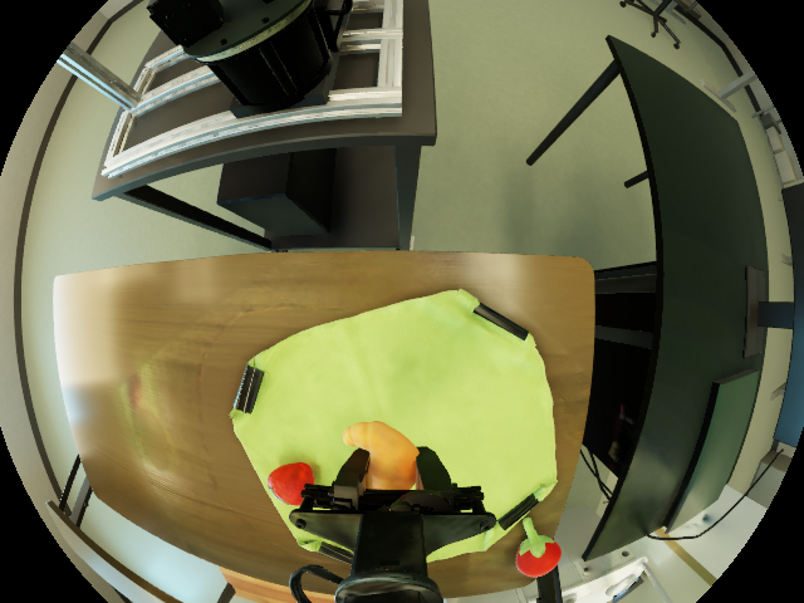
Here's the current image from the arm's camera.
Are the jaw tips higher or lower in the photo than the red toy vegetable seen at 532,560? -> The jaw tips are higher in the photo.
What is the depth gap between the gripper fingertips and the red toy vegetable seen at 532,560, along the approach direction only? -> Approx. 0.9 inches.
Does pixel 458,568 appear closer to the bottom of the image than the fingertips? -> Yes.
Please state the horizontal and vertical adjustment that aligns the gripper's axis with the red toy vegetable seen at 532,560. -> You'd move 5.6 inches right and 6.6 inches down.
